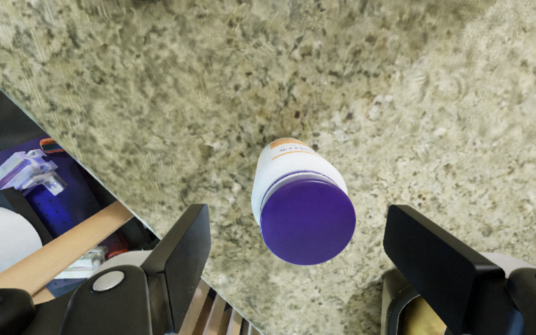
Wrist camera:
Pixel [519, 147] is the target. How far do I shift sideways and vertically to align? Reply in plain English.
In the plane at right angles to the fingers, the tool must move to align with pixel [519, 147] by 208 millimetres to the right and 17 millimetres up.
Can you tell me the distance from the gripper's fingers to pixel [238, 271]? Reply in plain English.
The distance from the fingertips to pixel [238, 271] is 150 millimetres.
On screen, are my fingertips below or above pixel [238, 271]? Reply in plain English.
In the 2D image, the fingertips are above pixel [238, 271].
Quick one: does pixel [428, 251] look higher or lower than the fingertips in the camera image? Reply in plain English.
Pixel [428, 251] is lower in the camera image.
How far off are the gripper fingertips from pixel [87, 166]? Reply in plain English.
From the fingertips, the distance to pixel [87, 166] comes to 196 millimetres.
